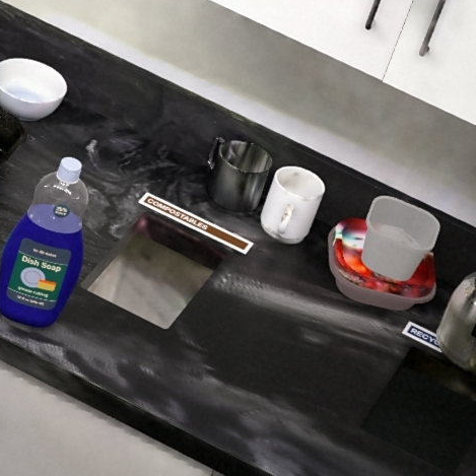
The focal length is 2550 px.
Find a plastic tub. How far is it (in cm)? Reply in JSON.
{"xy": [393, 248], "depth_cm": 373.1}
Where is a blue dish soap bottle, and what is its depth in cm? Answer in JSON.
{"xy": [38, 247], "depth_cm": 347.1}
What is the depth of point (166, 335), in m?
3.62
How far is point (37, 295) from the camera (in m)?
3.52
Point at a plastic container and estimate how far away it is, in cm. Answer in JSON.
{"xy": [359, 282], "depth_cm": 374.7}
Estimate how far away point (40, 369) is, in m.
3.52
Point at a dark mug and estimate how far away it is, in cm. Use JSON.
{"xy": [243, 157], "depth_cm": 394.0}
